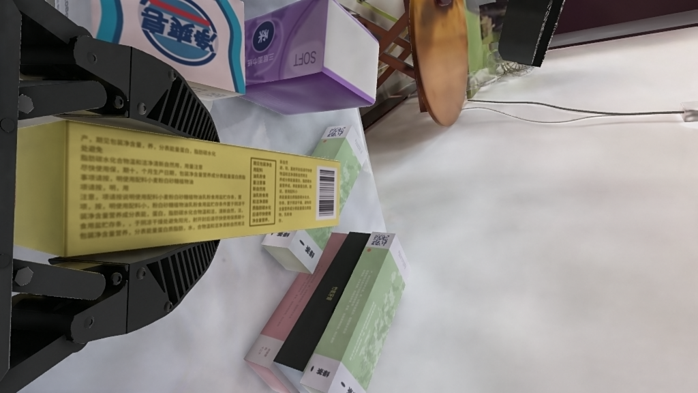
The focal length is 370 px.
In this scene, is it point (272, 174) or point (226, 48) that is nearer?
point (272, 174)

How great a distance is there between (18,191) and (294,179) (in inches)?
4.44

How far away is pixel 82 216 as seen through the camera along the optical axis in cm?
11.7

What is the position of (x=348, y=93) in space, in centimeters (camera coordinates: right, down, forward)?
(0.0, -9.1, 32.8)

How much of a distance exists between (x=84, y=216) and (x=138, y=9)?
0.12 meters

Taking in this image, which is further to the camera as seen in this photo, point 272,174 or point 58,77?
point 272,174

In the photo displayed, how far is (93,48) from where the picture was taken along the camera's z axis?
0.10 metres

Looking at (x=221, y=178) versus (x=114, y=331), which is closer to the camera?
(x=114, y=331)

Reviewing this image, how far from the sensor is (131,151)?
0.13 m

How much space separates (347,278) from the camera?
41.9cm

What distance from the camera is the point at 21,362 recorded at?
0.281ft

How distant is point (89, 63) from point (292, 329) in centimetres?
33.8

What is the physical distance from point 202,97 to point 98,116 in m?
0.14

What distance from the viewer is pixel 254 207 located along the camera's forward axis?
17.9 cm

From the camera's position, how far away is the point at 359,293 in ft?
1.29

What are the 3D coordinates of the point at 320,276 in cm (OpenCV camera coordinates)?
(-3.3, 9.4, 43.7)

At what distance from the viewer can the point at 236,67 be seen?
239mm
